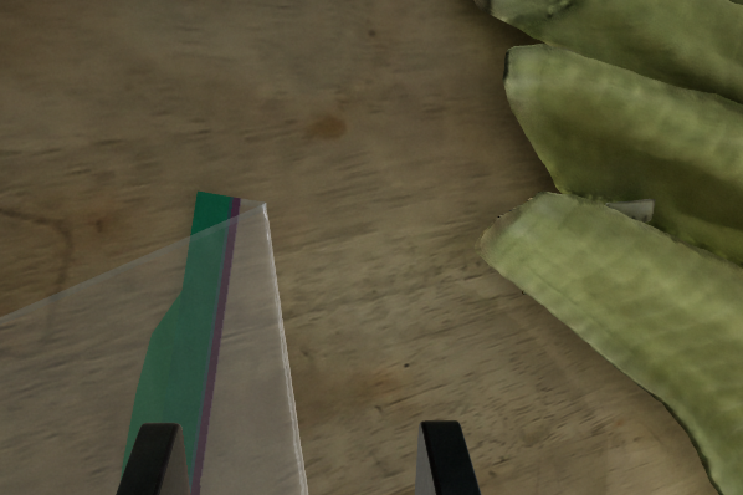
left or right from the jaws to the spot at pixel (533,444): right
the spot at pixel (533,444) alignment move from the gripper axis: 7.9 centimeters to the right and 7.0 centimeters down
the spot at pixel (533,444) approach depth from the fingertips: 9.7 centimeters
